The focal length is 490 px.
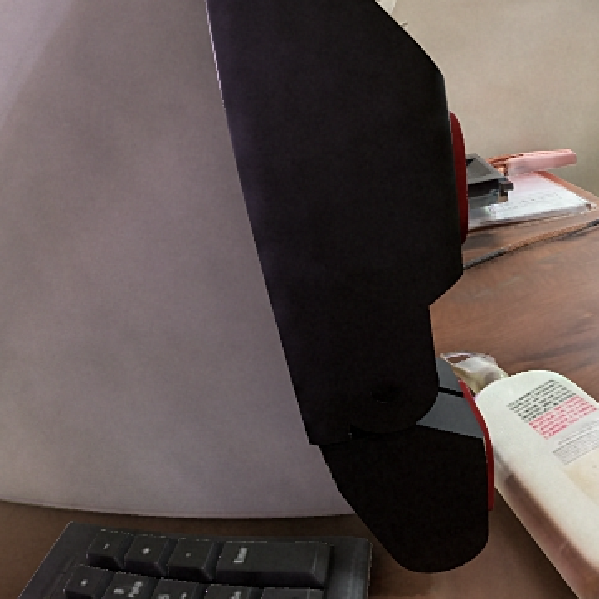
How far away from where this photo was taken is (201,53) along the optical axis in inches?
4.90

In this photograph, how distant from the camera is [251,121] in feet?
0.25

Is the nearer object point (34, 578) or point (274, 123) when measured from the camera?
point (274, 123)

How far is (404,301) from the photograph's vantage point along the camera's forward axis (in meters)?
0.09

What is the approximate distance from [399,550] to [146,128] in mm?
137

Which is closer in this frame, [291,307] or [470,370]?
[291,307]

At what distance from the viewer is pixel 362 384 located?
0.303 ft

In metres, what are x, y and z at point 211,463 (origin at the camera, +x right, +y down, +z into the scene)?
(-0.036, 0.064, 0.183)

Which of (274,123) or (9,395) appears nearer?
(274,123)

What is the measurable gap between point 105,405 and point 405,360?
141 mm

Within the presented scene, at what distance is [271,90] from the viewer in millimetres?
74

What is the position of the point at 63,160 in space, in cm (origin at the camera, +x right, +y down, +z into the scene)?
(-8.1, -4.5, 14.8)

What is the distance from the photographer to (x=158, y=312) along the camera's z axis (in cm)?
16.1

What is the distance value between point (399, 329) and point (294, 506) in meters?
0.12

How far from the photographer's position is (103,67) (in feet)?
0.43

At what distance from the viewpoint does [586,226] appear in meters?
0.37

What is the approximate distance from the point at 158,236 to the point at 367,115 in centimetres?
9.4
